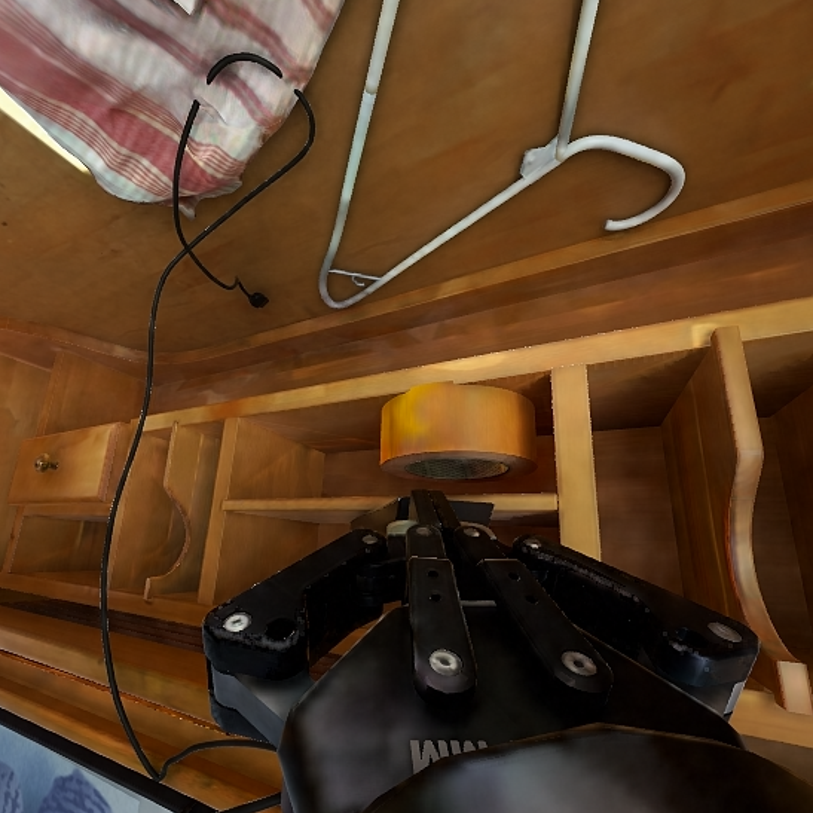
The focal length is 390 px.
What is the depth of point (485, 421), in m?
0.250
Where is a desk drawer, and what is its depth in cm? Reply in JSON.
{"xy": [91, 477], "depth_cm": 39.9}
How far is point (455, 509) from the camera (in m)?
0.193
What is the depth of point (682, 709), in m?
0.072
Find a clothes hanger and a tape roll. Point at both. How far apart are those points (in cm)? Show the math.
Clothes hanger: at (537, 158), depth ≈ 26.2 cm
Tape roll: at (430, 418), depth ≈ 25.6 cm
Gap in the image plane ≈ 19.0 cm
Depth gap = 26.2 - 25.6 = 0.6 cm
Total distance = sqrt(gap in the image plane^2 + depth gap^2) = sqrt(19.0^2 + 0.6^2) = 19.0 cm
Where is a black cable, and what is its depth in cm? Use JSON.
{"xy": [259, 302], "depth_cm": 42.0}
